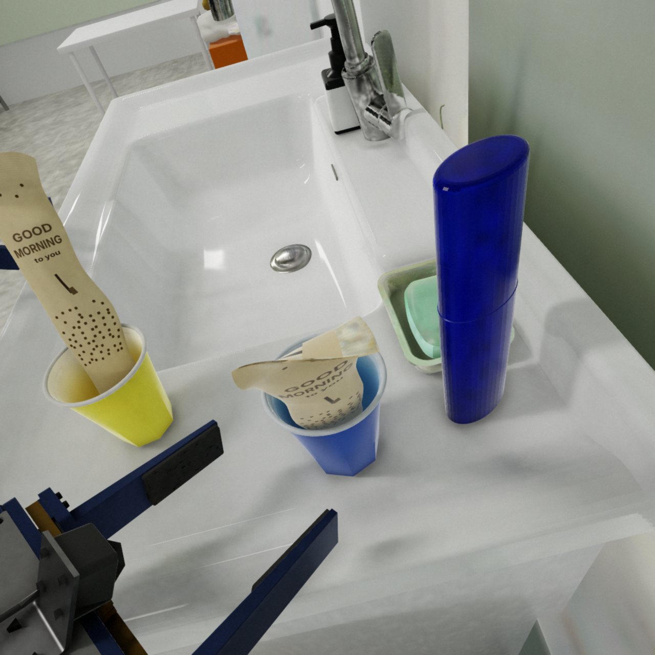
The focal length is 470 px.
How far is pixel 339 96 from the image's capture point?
61.4cm

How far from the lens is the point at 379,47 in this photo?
47.4 cm

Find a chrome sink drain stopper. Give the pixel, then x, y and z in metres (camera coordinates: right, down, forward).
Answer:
(295,257), at (-0.048, -0.105, 0.703)

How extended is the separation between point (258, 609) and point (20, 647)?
89 mm

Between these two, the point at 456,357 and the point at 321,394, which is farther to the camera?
the point at 456,357

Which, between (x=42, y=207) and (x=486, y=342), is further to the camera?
(x=42, y=207)

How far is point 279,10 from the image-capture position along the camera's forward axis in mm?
1549

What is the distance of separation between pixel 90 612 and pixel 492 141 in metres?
0.26

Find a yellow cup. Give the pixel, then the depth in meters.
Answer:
(146, 422), 0.348 meters

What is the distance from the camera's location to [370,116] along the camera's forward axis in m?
0.58

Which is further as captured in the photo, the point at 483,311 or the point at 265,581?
the point at 483,311

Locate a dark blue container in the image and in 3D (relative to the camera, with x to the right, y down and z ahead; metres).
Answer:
[472,196], at (0.061, -0.055, 0.196)

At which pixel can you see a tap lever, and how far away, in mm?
[390, 79], 506 mm

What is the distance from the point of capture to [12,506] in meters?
0.23

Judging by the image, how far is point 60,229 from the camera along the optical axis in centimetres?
31.2

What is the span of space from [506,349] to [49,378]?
30.9cm

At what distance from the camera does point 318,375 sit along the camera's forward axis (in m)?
0.18

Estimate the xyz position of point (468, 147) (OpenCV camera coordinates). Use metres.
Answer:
(0.065, -0.083, 0.216)

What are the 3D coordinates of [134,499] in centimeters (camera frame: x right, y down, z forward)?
(-10.6, 9.4, 25.6)

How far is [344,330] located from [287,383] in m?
0.04

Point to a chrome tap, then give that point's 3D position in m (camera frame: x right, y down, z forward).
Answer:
[368,104], at (0.050, -0.274, 0.573)

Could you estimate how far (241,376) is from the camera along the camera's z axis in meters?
0.15

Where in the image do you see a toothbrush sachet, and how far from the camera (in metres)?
[25,208], 0.302 metres
